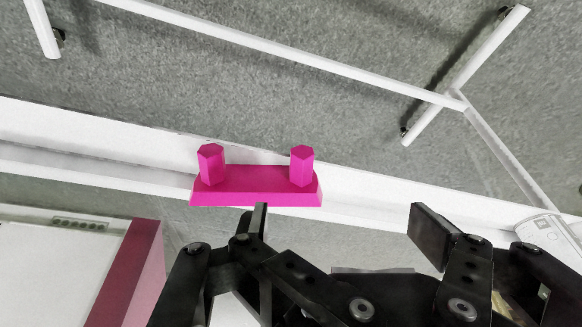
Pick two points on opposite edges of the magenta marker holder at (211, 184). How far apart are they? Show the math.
Physical size ≈ 13.1 cm
Opposite edges: (197, 174), (317, 176)
Apparent size = √((317 − 197)² + (176 − 174)²) = 120 px
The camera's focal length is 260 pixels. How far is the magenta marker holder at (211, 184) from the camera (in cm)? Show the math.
Distance from the camera = focal length × physical size / apparent size = 260 × 13.1 / 120 = 28.4 cm
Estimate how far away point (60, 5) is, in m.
0.765
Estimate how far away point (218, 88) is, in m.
0.977
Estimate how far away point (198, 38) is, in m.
0.841
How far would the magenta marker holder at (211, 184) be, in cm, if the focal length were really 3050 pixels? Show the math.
Distance from the camera = focal length × physical size / apparent size = 3050 × 13.1 / 120 = 333.0 cm
